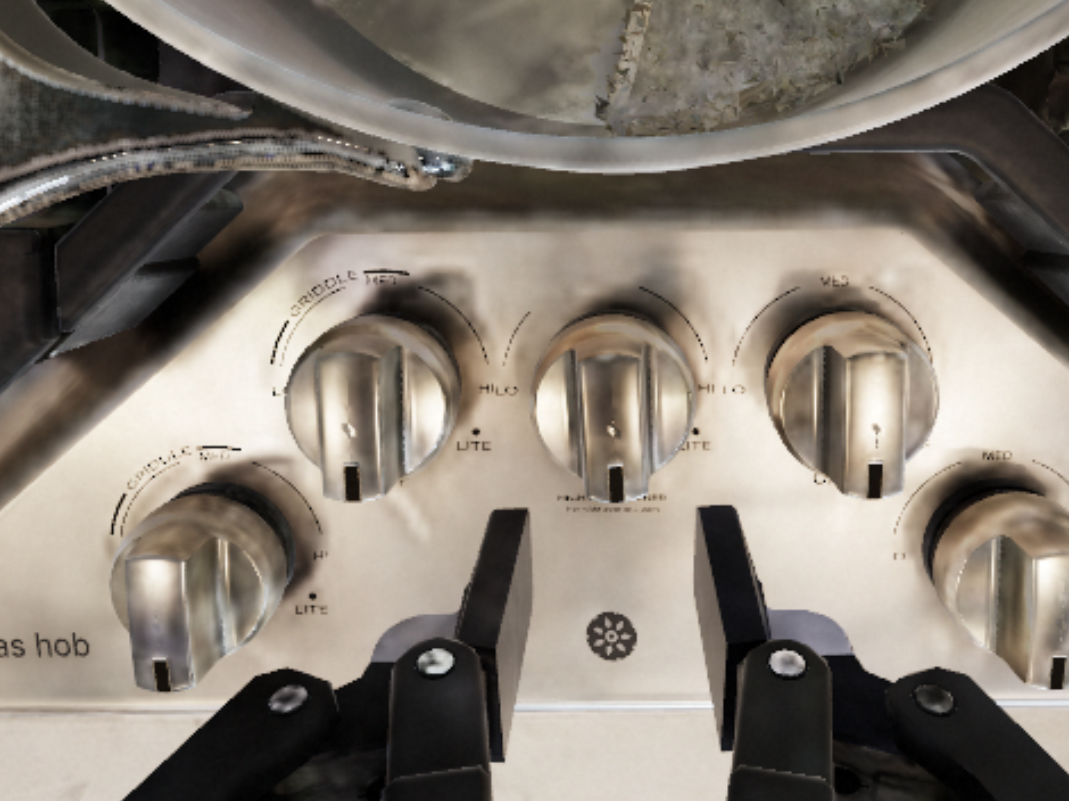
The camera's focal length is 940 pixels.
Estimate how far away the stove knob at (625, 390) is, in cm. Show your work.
Actual size ≈ 4.3 cm
Endpoints: (555, 461), (675, 341)
Size in pixels = √((675 - 555)² + (461 - 341)²) = 170 px
Depth = focal length × actual size / size in pixels = 940 × 4.3 / 170 = 23.8 cm
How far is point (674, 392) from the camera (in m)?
0.235
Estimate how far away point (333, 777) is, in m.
0.122
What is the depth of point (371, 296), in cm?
25.5
